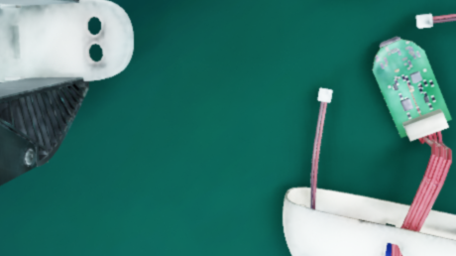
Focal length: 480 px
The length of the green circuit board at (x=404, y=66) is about 0.043 metres.
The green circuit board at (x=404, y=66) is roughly 0.022 metres across.
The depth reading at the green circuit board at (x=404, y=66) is 0.200 metres.
